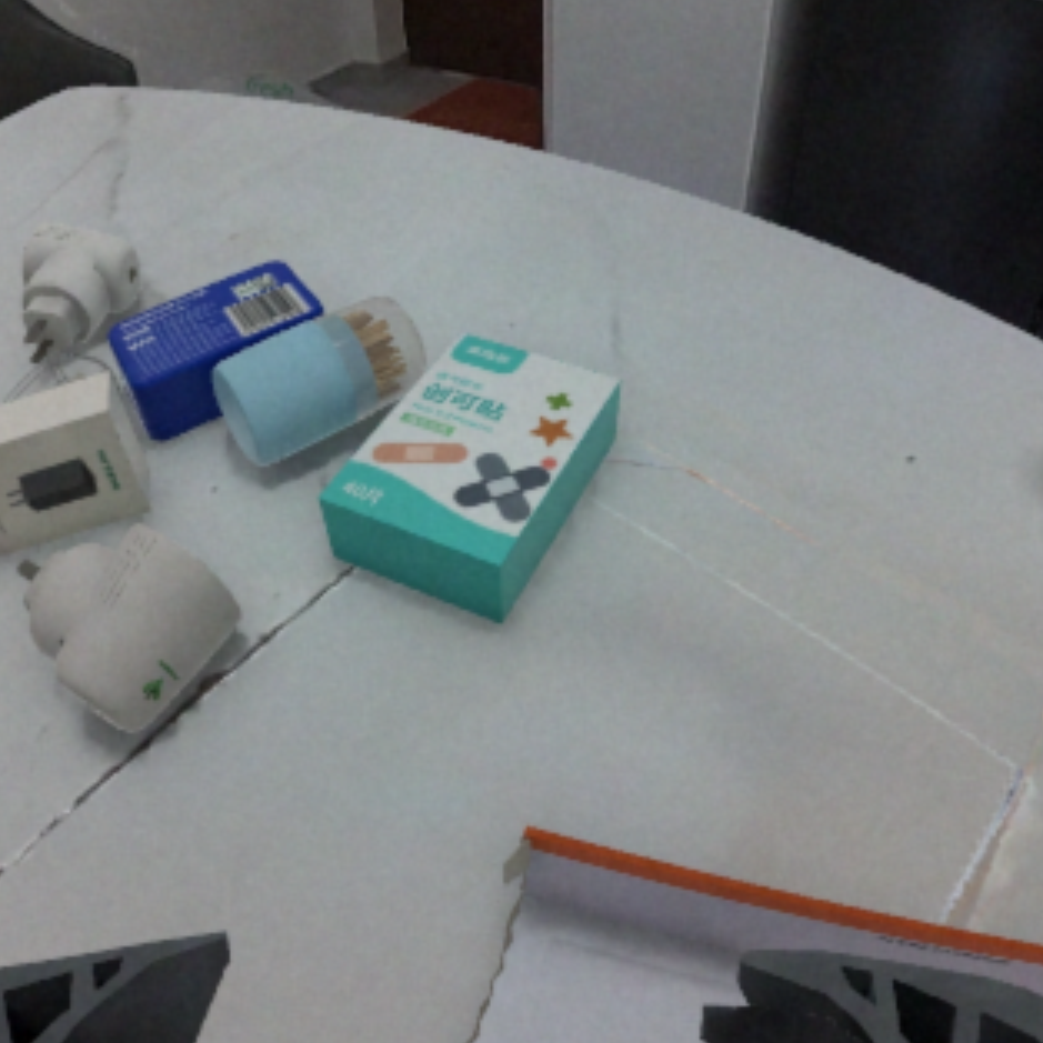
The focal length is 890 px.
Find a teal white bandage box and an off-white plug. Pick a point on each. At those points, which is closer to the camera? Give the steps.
Teal white bandage box: pixel (494, 484), depth ~ 28.4 cm
Off-white plug: pixel (151, 601), depth ~ 24.4 cm
Compare the depths: 24.4 < 28.4
Closer to the camera: off-white plug
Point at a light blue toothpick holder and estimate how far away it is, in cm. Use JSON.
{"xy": [298, 394], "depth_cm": 30.8}
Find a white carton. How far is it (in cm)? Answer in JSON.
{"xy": [41, 461], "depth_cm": 28.7}
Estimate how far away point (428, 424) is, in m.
0.30
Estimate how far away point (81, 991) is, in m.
0.08
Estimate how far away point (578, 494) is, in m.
0.32
